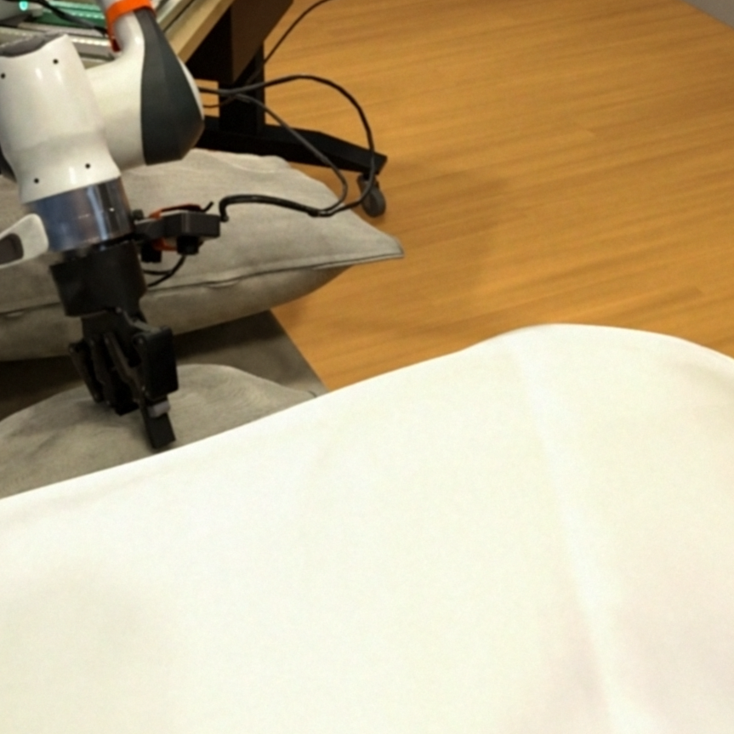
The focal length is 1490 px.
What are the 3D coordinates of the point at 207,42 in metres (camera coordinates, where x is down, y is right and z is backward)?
(-0.519, -0.256, -2.388)

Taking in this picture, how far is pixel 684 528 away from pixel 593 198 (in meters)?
2.25

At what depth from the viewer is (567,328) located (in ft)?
3.86

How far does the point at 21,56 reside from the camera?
1204mm

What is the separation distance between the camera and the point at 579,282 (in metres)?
2.85

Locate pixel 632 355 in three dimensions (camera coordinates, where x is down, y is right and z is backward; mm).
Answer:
(-8, 188, -1060)

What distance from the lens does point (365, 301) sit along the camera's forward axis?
109.53 inches

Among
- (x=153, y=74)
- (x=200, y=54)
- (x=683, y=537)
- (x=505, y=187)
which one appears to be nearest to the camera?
(x=683, y=537)

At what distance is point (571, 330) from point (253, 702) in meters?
0.47

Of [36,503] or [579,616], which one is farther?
[36,503]

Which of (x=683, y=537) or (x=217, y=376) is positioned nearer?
(x=683, y=537)

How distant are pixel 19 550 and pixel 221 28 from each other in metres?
1.64

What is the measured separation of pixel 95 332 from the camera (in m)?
1.28

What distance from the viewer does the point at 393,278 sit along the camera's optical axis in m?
2.85

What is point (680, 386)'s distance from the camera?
103.5cm

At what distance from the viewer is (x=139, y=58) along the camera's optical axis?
4.305 feet

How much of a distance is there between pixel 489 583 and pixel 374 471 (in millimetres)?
102

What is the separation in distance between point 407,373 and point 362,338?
1619 mm

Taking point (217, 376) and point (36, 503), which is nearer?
point (36, 503)

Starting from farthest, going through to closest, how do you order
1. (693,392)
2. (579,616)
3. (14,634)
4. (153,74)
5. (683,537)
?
(153,74)
(693,392)
(683,537)
(579,616)
(14,634)

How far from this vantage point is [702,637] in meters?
0.87

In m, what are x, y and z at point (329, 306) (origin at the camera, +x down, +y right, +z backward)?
(-0.112, -0.069, -2.765)

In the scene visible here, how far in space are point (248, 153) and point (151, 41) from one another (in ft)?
5.61
